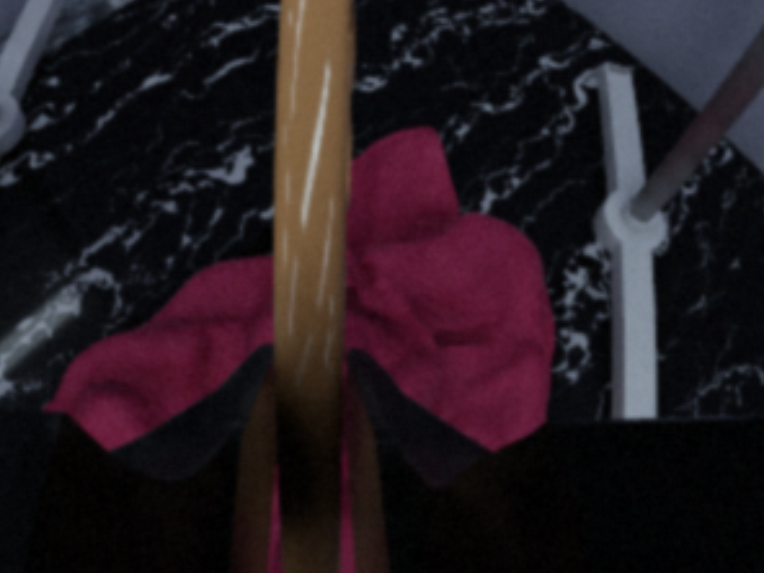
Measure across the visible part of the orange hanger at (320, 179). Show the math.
Real size ≈ 1.4 cm
Edge pixels: (274, 178), (350, 181)
Size in pixels = √((350 − 274)² + (181 − 178)²) = 76 px
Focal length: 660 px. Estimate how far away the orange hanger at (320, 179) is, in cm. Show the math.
Depth = focal length × real size / size in pixels = 660 × 1.4 / 76 = 12.2 cm
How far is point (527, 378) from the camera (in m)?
0.45
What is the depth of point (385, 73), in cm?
56.2
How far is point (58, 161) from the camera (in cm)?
51.2
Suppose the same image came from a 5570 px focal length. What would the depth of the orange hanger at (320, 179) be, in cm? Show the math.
Depth = focal length × real size / size in pixels = 5570 × 1.4 / 76 = 102.6 cm
